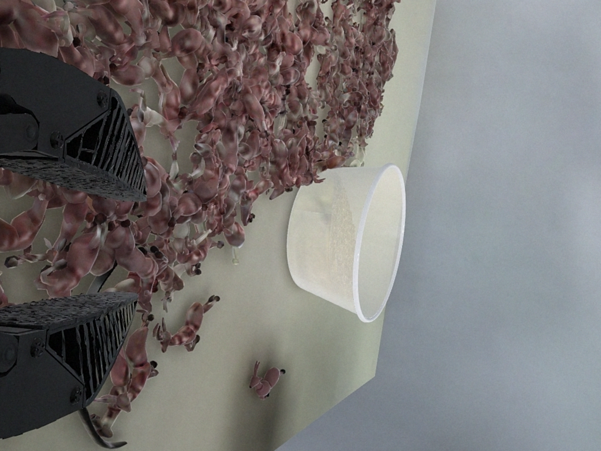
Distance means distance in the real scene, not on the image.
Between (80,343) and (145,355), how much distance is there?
155 millimetres

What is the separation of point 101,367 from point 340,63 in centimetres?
40.0

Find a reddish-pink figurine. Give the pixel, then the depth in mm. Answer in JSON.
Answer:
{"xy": [253, 142], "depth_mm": 350}

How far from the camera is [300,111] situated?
0.41 m

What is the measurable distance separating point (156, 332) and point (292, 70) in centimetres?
20.3

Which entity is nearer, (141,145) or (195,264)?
(141,145)

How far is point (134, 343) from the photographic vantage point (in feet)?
0.93

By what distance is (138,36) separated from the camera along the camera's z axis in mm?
243

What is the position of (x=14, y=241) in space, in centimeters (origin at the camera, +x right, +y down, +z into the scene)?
(-11.3, 0.6, 20.6)

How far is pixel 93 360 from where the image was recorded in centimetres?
15.1

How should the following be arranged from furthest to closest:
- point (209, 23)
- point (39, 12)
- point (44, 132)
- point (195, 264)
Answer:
1. point (195, 264)
2. point (209, 23)
3. point (39, 12)
4. point (44, 132)

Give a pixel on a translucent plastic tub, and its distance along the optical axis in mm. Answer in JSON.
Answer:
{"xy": [343, 259], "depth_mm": 421}

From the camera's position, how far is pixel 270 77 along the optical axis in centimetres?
36.1

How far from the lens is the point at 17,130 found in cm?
11.3

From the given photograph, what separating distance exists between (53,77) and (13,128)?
0.02 meters

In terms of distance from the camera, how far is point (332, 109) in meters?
0.49

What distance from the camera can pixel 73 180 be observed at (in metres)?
0.16

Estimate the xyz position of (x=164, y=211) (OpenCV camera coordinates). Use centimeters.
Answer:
(-7.2, -0.7, 27.5)

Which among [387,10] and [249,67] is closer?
[249,67]
